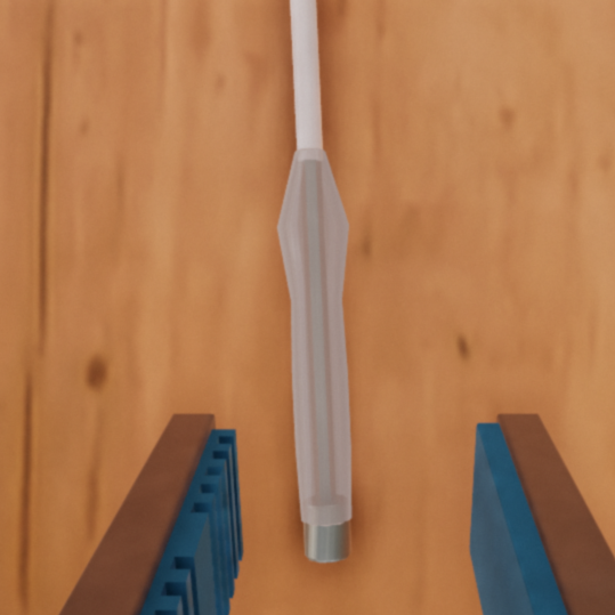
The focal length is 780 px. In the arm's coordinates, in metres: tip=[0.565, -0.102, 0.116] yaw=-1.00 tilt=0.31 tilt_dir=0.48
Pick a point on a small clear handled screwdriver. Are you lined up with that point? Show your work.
Small clear handled screwdriver: at (322, 380)
Where the gripper would land: (351, 431)
Offset right in the picture ~ -0.005 m
Offset up in the picture ~ 0.012 m
Picture right, in the arm's axes = (cos(yaw), sin(yaw)) = (cos(-1.00), sin(-1.00)) = (0.540, -0.841)
Picture up, in the arm's axes = (-sin(yaw), cos(yaw)) = (0.841, 0.540)
Move = offset right * picture right + offset up * picture up = -0.005 * (0.540, -0.841) + 0.012 * (0.841, 0.540) = (0.007, 0.011) m
Goal = tip + move = (0.565, -0.102) + (0.007, 0.011) = (0.572, -0.091) m
Distance to move = sqrt(0.007**2 + 0.011**2) = 0.013 m
Lined up (within 0.02 m)? 0.013 < 0.02, so yes
